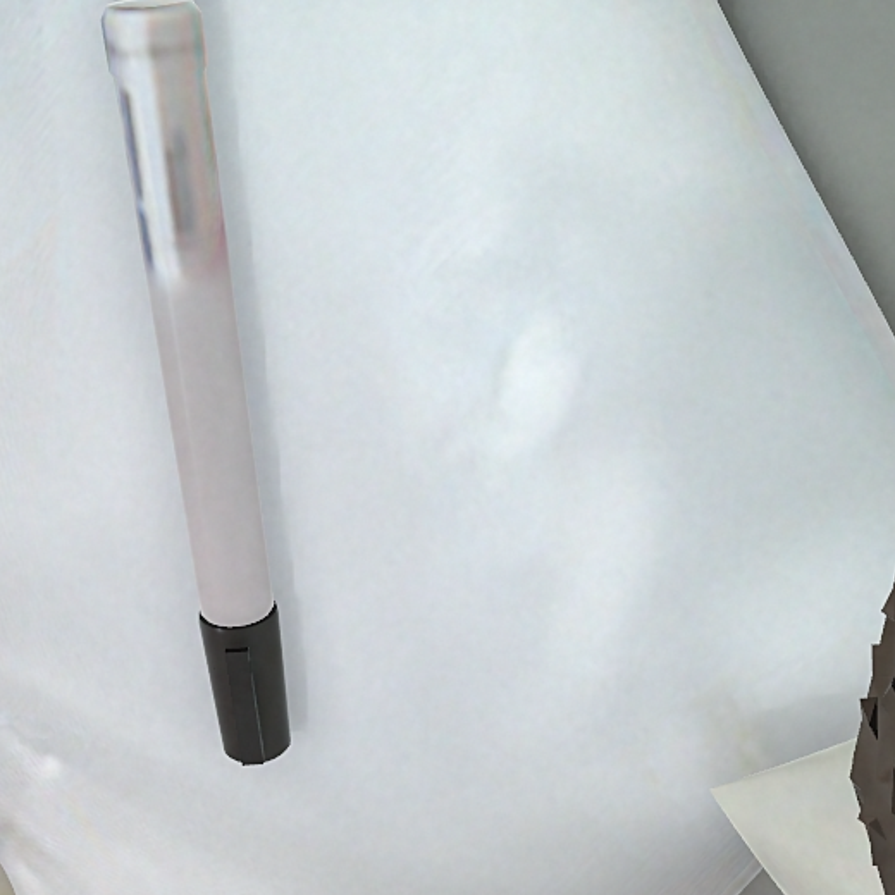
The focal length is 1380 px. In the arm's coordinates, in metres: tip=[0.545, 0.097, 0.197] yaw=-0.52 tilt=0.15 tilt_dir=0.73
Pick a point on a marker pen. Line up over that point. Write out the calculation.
Marker pen: pixel (172, 31)
Spot straight below the gripper: (391, 178)
Offset right in the image ≈ -0.034 m
Offset up in the image ≈ 0.028 m
Image right, in the arm's axes = (cos(yaw), sin(yaw)) = (cos(-0.52), sin(-0.52)) = (0.868, -0.497)
Image up, in the arm's axes = (-sin(yaw), cos(yaw)) = (0.497, 0.868)
Move = offset right × image right + offset up × image up = -0.034 × (0.868, -0.497) + 0.028 × (0.497, 0.868) = (-0.016, 0.041) m
Target = tip + move = (0.545, 0.097) + (-0.016, 0.041) = (0.529, 0.138) m
Length of the move = √((-0.016)² + 0.041²) = 0.044 m
Already lined up (within 0.02 m)? 0.044 ≥ 0.02, so no
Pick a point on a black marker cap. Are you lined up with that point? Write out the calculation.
Black marker cap: pixel (238, 703)
Spot straight below the gripper: (391, 178)
Offset right in the image ≈ -0.033 m
Offset up in the image ≈ -0.102 m
Image right, in the arm's axes = (cos(yaw), sin(yaw)) = (cos(-0.52), sin(-0.52)) = (0.868, -0.497)
Image up, in the arm's axes = (-sin(yaw), cos(yaw)) = (0.497, 0.868)
Move = offset right × image right + offset up × image up = -0.033 × (0.868, -0.497) + (-0.102) × (0.497, 0.868) = (-0.079, -0.072) m
Target = tip + move = (0.545, 0.097) + (-0.079, -0.072) = (0.466, 0.025) m
Length of the move = √((-0.079)² + (-0.072)²) = 0.107 m
Lined up (within 0.02 m)? 0.107 ≥ 0.02, so no
